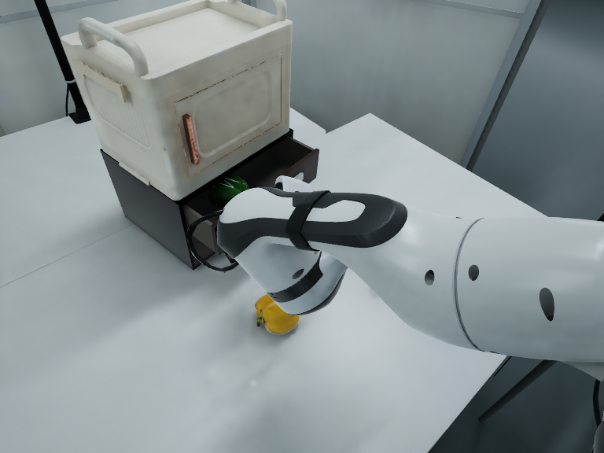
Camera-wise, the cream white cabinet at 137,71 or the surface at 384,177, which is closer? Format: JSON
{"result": "cream white cabinet at 137,71"}
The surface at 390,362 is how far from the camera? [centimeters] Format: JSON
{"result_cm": 78.9}
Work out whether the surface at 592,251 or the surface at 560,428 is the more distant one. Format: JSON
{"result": "surface at 560,428"}
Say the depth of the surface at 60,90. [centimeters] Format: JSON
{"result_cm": 128.2}
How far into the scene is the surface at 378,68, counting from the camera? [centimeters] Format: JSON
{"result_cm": 157.5}
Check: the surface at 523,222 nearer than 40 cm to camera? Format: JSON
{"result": true}
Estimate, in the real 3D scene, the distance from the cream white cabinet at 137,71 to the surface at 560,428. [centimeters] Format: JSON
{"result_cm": 175.6}
